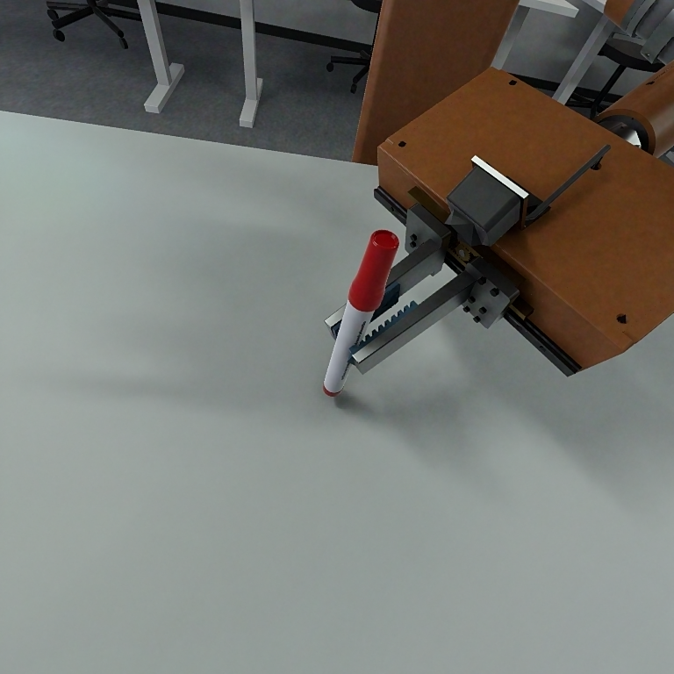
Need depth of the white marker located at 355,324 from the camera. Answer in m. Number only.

0.141

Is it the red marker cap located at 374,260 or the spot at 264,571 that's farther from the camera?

spot at 264,571

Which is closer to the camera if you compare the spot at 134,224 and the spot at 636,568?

spot at 636,568

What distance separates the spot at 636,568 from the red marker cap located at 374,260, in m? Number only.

0.251

